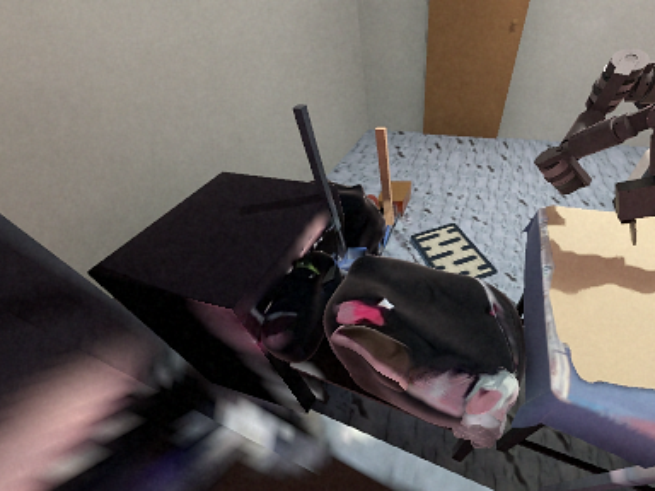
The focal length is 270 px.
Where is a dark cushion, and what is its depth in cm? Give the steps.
Pixel: (386, 355)
Edges: (331, 340), (409, 379)
Apparent span = √((409 - 331)² + (379 - 340)²) = 87 px
True span ≈ 19.2 cm
Distance = focal length × true span / apparent span = 270 × 19.2 / 87 = 59.6 cm
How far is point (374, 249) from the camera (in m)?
1.42
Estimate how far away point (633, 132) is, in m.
0.61
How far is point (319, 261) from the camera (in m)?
0.96
